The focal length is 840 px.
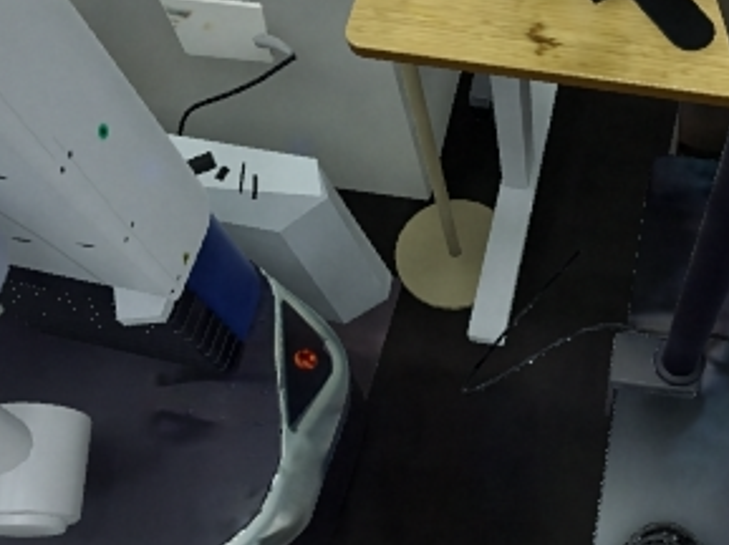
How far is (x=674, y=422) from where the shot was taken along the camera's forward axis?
0.754 m

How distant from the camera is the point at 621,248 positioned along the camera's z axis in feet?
5.393

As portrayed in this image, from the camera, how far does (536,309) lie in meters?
1.624

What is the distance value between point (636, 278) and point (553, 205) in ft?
2.982

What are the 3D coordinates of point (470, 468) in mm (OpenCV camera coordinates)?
(192, 357, 1509)

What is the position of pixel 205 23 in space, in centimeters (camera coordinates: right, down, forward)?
(-23.4, -38.1, 147.5)

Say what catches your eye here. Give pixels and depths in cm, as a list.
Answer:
- black metal bookend (664,11): 84.6 cm

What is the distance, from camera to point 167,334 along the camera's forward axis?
118.6 cm

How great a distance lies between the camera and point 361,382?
1.624m

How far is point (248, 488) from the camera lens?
47.99 inches

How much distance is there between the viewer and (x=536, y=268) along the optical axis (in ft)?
5.459

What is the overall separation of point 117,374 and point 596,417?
0.806 metres

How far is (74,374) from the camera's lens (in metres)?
1.360
